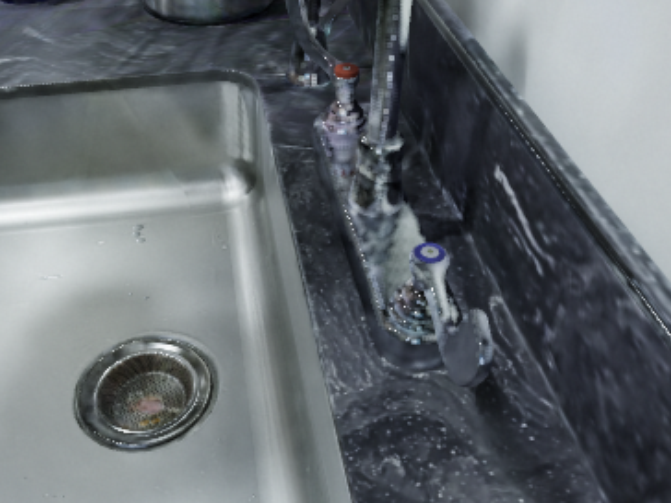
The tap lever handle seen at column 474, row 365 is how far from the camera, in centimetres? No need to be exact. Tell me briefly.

I'd say 26 cm.

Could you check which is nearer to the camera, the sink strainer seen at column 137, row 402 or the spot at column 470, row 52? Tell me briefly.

The spot at column 470, row 52.

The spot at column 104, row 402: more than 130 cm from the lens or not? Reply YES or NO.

NO

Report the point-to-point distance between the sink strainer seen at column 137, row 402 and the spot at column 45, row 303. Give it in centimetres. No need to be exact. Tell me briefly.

About 14 cm, straight-line.

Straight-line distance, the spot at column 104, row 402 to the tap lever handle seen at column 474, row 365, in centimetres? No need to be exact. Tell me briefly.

38 cm

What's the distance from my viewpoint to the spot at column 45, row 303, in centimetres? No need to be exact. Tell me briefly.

About 60 cm.

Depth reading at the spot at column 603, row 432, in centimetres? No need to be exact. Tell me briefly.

Roughly 32 cm.

